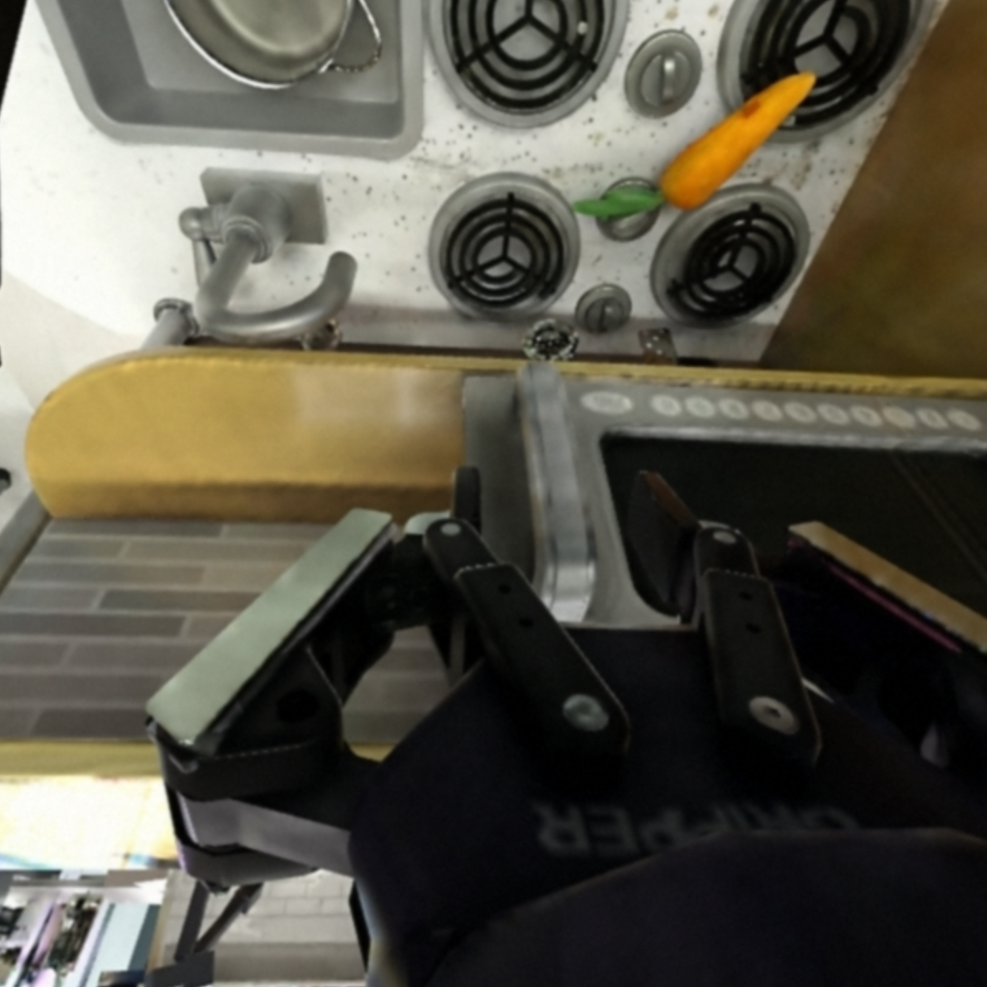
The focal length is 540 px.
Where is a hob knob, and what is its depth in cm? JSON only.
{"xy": [655, 90], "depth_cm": 38.4}
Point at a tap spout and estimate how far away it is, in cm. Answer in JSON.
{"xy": [212, 291], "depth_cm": 33.6}
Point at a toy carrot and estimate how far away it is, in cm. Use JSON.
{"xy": [718, 144], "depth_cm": 38.5}
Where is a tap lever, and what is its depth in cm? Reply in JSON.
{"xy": [202, 228], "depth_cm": 40.8}
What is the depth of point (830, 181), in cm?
43.9
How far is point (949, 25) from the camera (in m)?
0.357
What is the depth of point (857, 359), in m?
0.428
